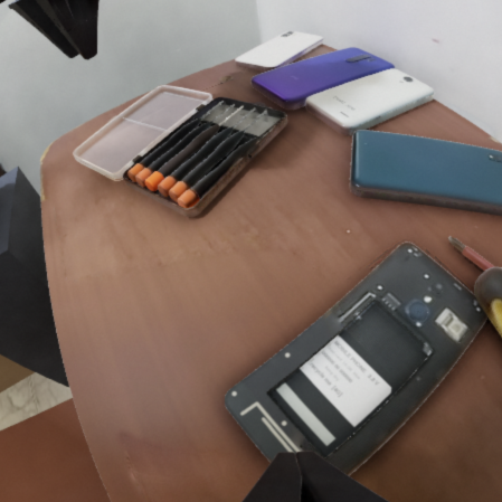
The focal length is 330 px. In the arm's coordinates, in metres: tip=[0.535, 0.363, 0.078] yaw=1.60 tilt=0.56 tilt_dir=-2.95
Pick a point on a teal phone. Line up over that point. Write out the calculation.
Teal phone: at (408, 166)
Where the gripper would land: (294, 460)
Offset right in the image ≈ 0.094 m
Offset up in the image ≈ 0.180 m
Image right, in the arm's axes = (cos(yaw), sin(yaw)) = (cos(1.60), sin(1.60)) = (-0.029, 1.000)
Image up, in the arm's axes = (-sin(yaw), cos(yaw)) = (-1.000, -0.029)
Move = offset right · image right + offset up · image up = 0.094 · (-0.029, 1.000) + 0.180 · (-1.000, -0.029) = (-0.183, 0.089) m
Goal = tip + move = (0.535, 0.363) + (-0.183, 0.089) = (0.352, 0.452) m
Distance to move = √((-0.183)² + 0.089²) = 0.203 m
Lined up before the move (within 0.02 m)? 0.203 ≥ 0.02, so no
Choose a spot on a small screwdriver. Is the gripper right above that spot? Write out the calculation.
Small screwdriver: at (220, 150)
Where the gripper would land: (294, 460)
Offset right in the image ≈ -0.045 m
Offset up in the image ≈ 0.208 m
Image right, in the arm's axes = (cos(yaw), sin(yaw)) = (cos(1.60), sin(1.60)) = (-0.029, 1.000)
Image up, in the arm's axes = (-sin(yaw), cos(yaw)) = (-1.000, -0.029)
Move = offset right · image right + offset up · image up = -0.045 · (-0.029, 1.000) + 0.208 · (-1.000, -0.029) = (-0.207, -0.051) m
Goal = tip + move = (0.535, 0.363) + (-0.207, -0.051) = (0.328, 0.312) m
Distance to move = √((-0.207)² + (-0.051)²) = 0.213 m
Lined up (within 0.02 m)? 0.213 ≥ 0.02, so no
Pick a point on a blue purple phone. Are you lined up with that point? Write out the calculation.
Blue purple phone: at (304, 84)
Where the gripper would land: (294, 460)
Offset right in the image ≈ 0.030 m
Offset up in the image ≈ 0.310 m
Image right, in the arm's axes = (cos(yaw), sin(yaw)) = (cos(1.60), sin(1.60)) = (-0.029, 1.000)
Image up, in the arm's axes = (-sin(yaw), cos(yaw)) = (-1.000, -0.029)
Move = offset right · image right + offset up · image up = 0.030 · (-0.029, 1.000) + 0.310 · (-1.000, -0.029) = (-0.311, 0.021) m
Goal = tip + move = (0.535, 0.363) + (-0.311, 0.021) = (0.224, 0.384) m
Distance to move = √((-0.311)² + 0.021²) = 0.312 m
Lined up (within 0.02 m)? 0.312 ≥ 0.02, so no
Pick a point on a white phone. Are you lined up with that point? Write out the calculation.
White phone: at (365, 97)
Where the gripper would land: (294, 460)
Offset right in the image ≈ 0.084 m
Offset up in the image ≈ 0.279 m
Image right, in the arm's axes = (cos(yaw), sin(yaw)) = (cos(1.60), sin(1.60)) = (-0.029, 1.000)
Image up, in the arm's axes = (-sin(yaw), cos(yaw)) = (-1.000, -0.029)
Move = offset right · image right + offset up · image up = 0.084 · (-0.029, 1.000) + 0.279 · (-1.000, -0.029) = (-0.281, 0.076) m
Goal = tip + move = (0.535, 0.363) + (-0.281, 0.076) = (0.254, 0.439) m
Distance to move = √((-0.281)² + 0.076²) = 0.291 m
Lined up (within 0.02 m)? 0.291 ≥ 0.02, so no
